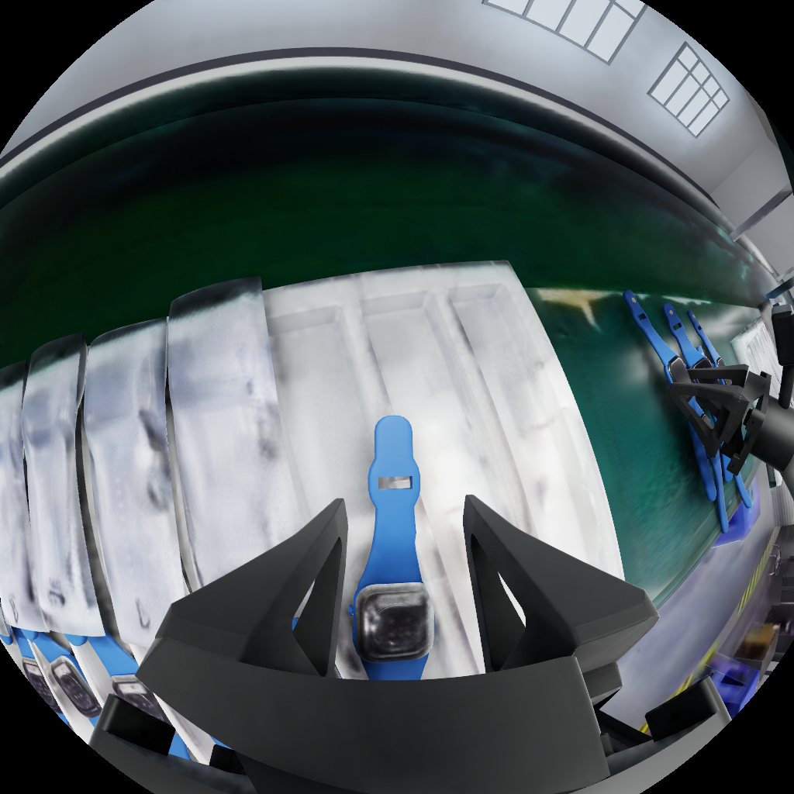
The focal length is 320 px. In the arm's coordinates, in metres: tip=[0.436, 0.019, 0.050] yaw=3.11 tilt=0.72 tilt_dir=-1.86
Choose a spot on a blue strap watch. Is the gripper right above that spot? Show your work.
Blue strap watch: pixel (387, 576)
Where the gripper would land: (388, 507)
Gap right in the image: about -0.001 m
Gap up in the image: about -0.037 m
Image right, in the arm's axes = (cos(yaw), sin(yaw)) = (cos(3.11), sin(3.11)) = (-1.000, 0.032)
Image up, in the arm's axes = (-sin(yaw), cos(yaw)) = (-0.032, -1.000)
Move = gap right * image right + gap up * image up = -0.001 * (-1.000, 0.032) + (-0.037) * (-0.032, -1.000) = (0.002, 0.037) m
New position = tip + move = (0.436, 0.019) + (0.002, 0.037) = (0.438, 0.056) m
Length of the move = sqrt(0.002^2 + 0.037^2) = 0.037 m
Lined up (within 0.02 m)? 0.037 >= 0.02, so no
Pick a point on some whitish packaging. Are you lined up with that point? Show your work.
Whitish packaging: pixel (219, 360)
Where the gripper would land: (388, 507)
Gap right in the image: about -0.083 m
Gap up in the image: about 0.064 m
Image right, in the arm's axes = (cos(yaw), sin(yaw)) = (cos(3.11), sin(3.11)) = (-1.000, 0.032)
Image up, in the arm's axes = (-sin(yaw), cos(yaw)) = (-0.032, -1.000)
Move = gap right * image right + gap up * image up = -0.083 * (-1.000, 0.032) + 0.064 * (-0.032, -1.000) = (0.081, -0.067) m
New position = tip + move = (0.436, 0.019) + (0.081, -0.067) = (0.517, -0.048) m
Length of the move = sqrt(0.081^2 + (-0.067)^2) = 0.105 m
Lined up (within 0.02 m)? 0.105 >= 0.02, so no
